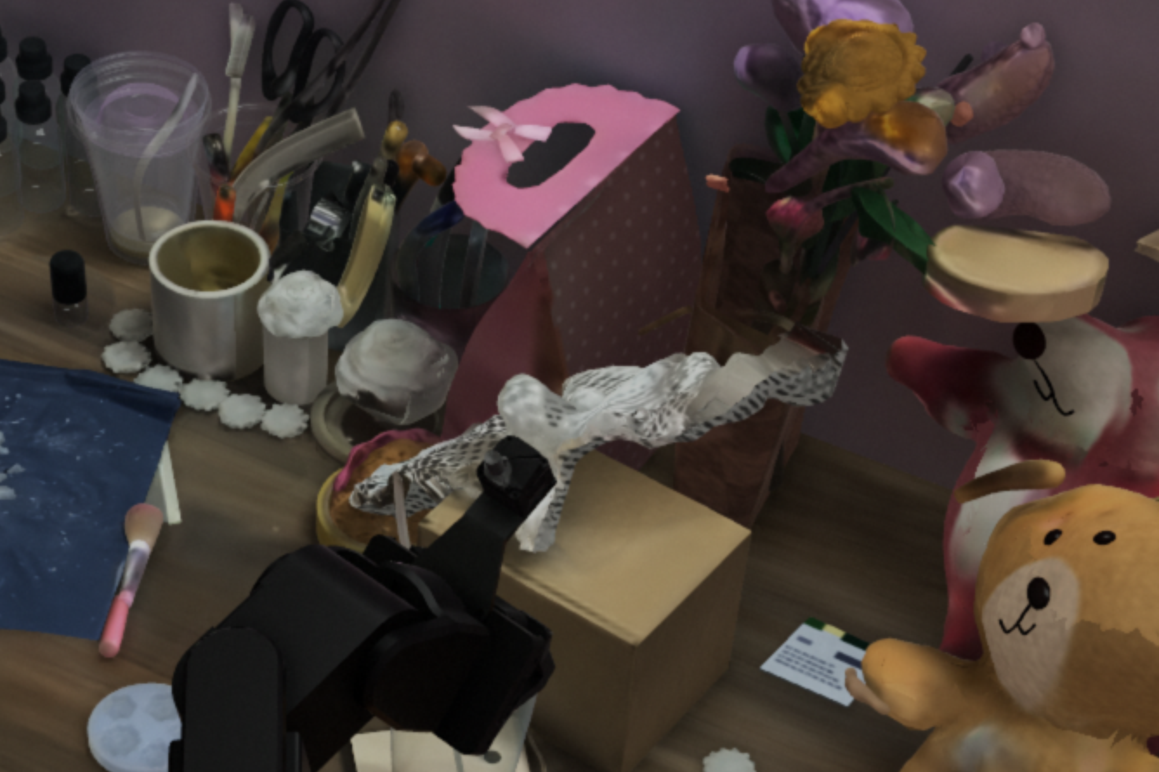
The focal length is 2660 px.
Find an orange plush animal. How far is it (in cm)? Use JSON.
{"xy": [1123, 557], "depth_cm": 137.7}
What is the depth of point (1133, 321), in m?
1.540
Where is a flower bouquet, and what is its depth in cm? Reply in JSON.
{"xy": [830, 122], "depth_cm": 138.0}
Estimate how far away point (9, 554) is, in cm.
163.5
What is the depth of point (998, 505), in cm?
150.9
